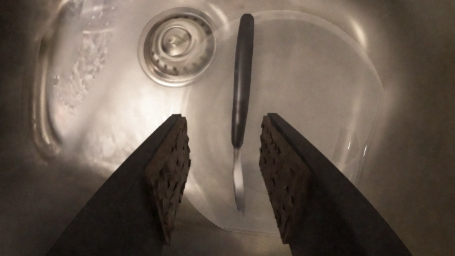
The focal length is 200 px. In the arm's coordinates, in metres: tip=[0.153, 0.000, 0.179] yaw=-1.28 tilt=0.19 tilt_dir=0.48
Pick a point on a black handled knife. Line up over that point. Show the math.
Black handled knife: pixel (243, 53)
Going straight down, the gripper lands at: (226, 118)
Offset right in the picture ~ 0.014 m
Offset up in the picture ~ 0.053 m
Picture right, in the arm's axes = (cos(yaw), sin(yaw)) = (cos(-1.28), sin(-1.28)) = (0.287, -0.958)
Picture up, in the arm's axes = (-sin(yaw), cos(yaw)) = (0.958, 0.287)
Move = offset right * picture right + offset up * picture up = 0.014 * (0.287, -0.958) + 0.053 * (0.958, 0.287) = (0.055, 0.002) m
Goal = tip + move = (0.153, 0.000) + (0.055, 0.002) = (0.208, 0.002) m
Length of the move = sqrt(0.055**2 + 0.002**2) = 0.055 m
Already lined up (within 0.02 m)? 0.055 >= 0.02, so no
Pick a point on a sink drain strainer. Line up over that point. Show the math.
Sink drain strainer: pixel (148, 26)
Going straight down, the gripper lands at: (226, 118)
Offset right in the picture ~ -0.077 m
Offset up in the picture ~ 0.097 m
Picture right, in the arm's axes = (cos(yaw), sin(yaw)) = (cos(-1.28), sin(-1.28)) = (0.287, -0.958)
Picture up, in the arm's axes = (-sin(yaw), cos(yaw)) = (0.958, 0.287)
Move = offset right * picture right + offset up * picture up = -0.077 * (0.287, -0.958) + 0.097 * (0.958, 0.287) = (0.071, 0.102) m
Goal = tip + move = (0.153, 0.000) + (0.071, 0.102) = (0.224, 0.102) m
Length of the move = sqrt(0.071**2 + 0.102**2) = 0.124 m
Already lined up (within 0.02 m)? 0.124 >= 0.02, so no
